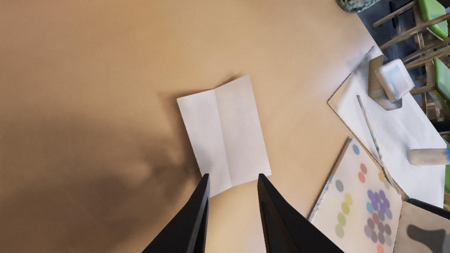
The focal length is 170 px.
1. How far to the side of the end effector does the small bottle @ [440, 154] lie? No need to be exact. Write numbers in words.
Right: thirty-two centimetres.
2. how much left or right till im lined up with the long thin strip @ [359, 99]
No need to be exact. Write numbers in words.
Right: twenty centimetres.
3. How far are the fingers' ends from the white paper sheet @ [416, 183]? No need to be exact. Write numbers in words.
Thirty-five centimetres.
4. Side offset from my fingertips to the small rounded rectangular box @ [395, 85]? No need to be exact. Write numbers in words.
Right: twenty-five centimetres.
